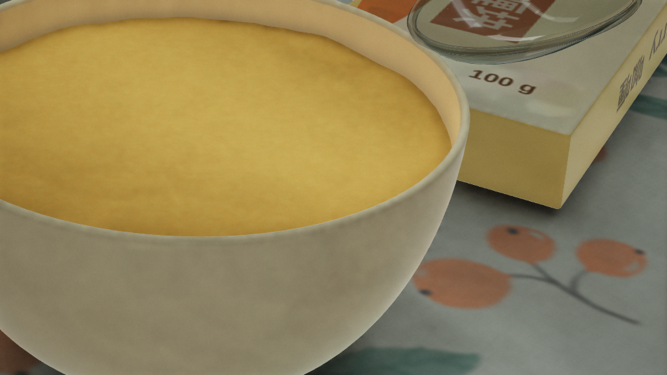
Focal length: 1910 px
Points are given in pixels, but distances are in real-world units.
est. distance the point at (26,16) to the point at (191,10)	3.9 centimetres
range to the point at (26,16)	42.6 centimetres
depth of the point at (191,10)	44.2 centimetres
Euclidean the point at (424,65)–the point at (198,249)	9.4 centimetres
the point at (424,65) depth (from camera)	41.5 centimetres
